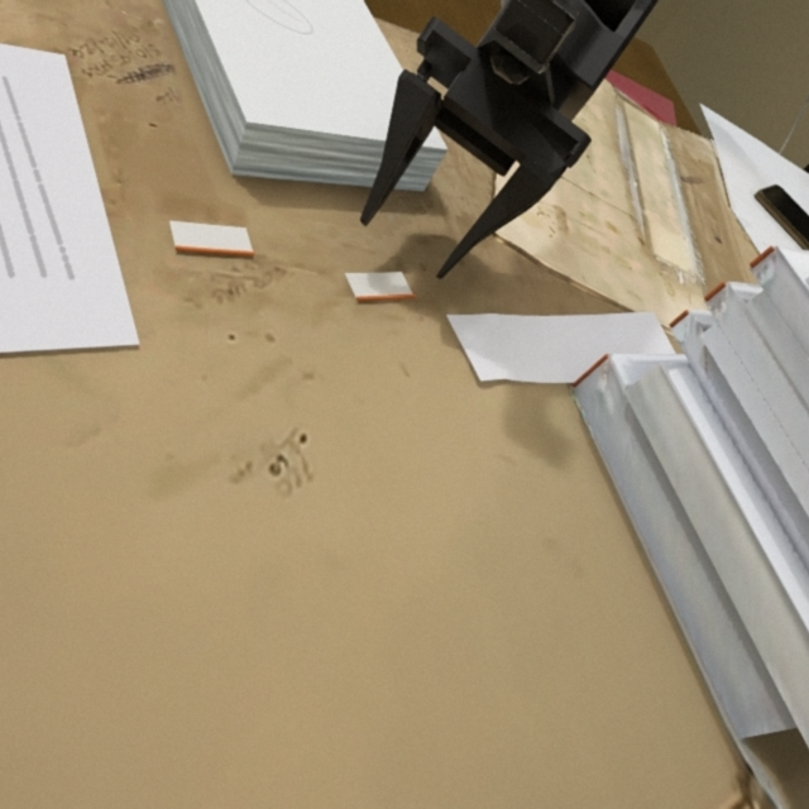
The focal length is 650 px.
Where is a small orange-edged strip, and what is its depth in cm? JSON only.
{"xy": [200, 240], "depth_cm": 34.2}
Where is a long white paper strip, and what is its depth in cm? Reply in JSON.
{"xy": [22, 264], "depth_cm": 28.6}
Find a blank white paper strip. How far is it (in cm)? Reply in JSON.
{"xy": [516, 339], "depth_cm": 42.2}
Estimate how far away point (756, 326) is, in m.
0.331
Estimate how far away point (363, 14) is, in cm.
48.1
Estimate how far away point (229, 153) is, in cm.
37.9
